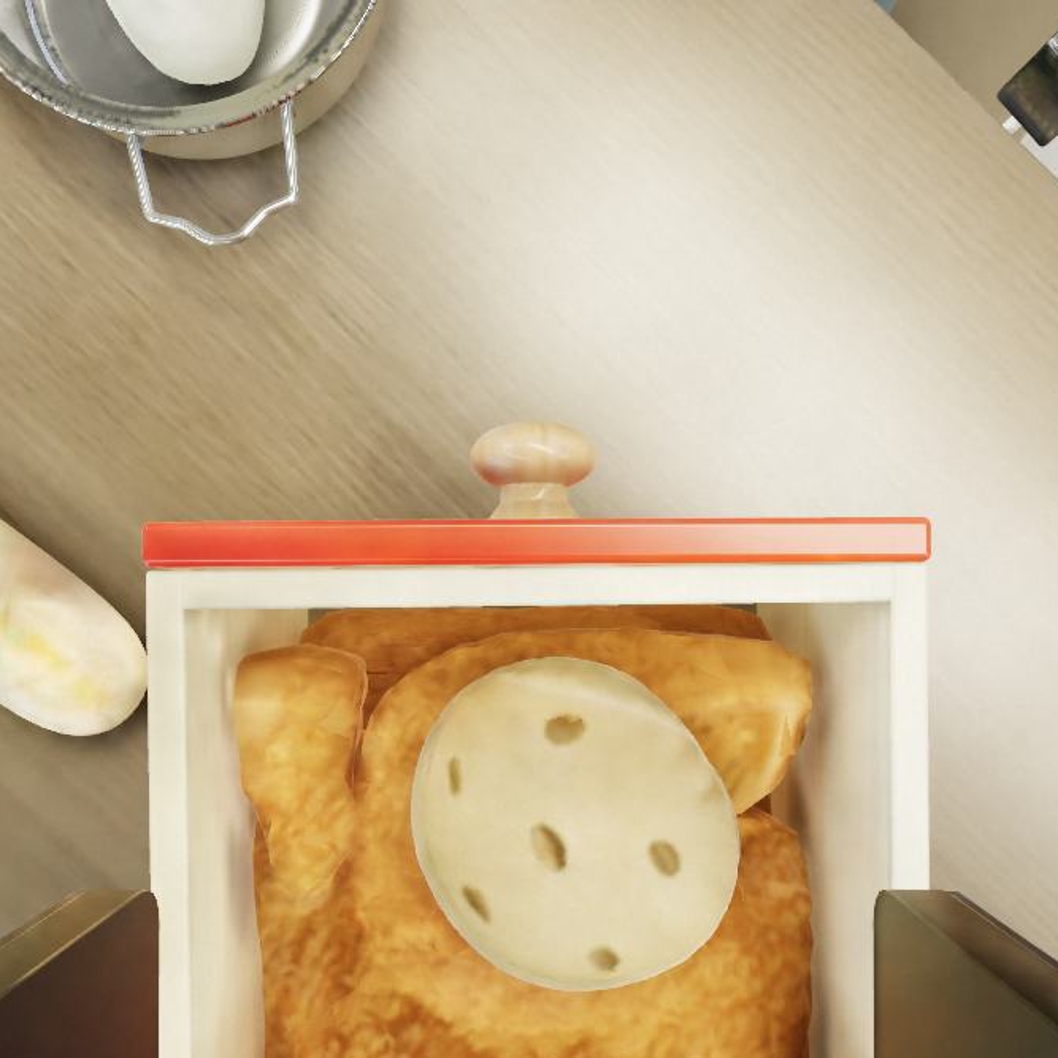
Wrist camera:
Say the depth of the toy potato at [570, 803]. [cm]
14.5

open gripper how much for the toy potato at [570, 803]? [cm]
4.8

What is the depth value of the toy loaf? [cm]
21.8

